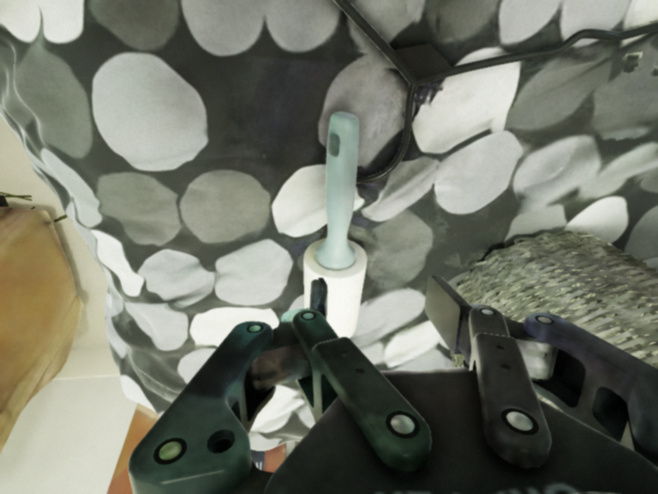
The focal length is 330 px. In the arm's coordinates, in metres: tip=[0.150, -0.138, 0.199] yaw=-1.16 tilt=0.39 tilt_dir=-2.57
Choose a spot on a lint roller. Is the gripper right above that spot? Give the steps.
Lint roller: at (343, 291)
Where the gripper would land: (343, 187)
Offset right in the image: about 0.001 m
Offset up in the image: about -0.100 m
Image right, in the arm's axes = (cos(yaw), sin(yaw)) = (cos(-1.16), sin(-1.16)) = (0.399, -0.917)
Image up, in the arm's axes = (-sin(yaw), cos(yaw)) = (0.917, 0.399)
Move = offset right * image right + offset up * image up = 0.001 * (0.399, -0.917) + (-0.100) * (0.917, 0.399) = (-0.091, -0.041) m
New position = tip + move = (0.150, -0.138) + (-0.091, -0.041) = (0.059, -0.179) m
Length of the move = sqrt((-0.091)^2 + (-0.041)^2) = 0.100 m
Lined up (within 0.02 m)? 0.100 >= 0.02, so no
